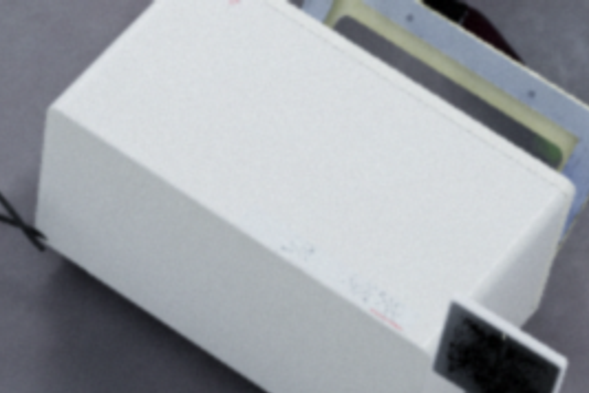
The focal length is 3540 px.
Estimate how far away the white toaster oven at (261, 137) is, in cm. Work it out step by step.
True span ~ 39.5 cm
Endpoints: (114, 39), (529, 316)
Apparent span = sqrt((529 - 114)**2 + (316 - 39)**2) = 499 px
Distance = focal length * true span / apparent span = 3540 * 39.5 / 499 = 280.2 cm
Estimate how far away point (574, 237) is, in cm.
296.4
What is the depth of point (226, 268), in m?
2.736
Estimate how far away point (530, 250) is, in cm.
272.6
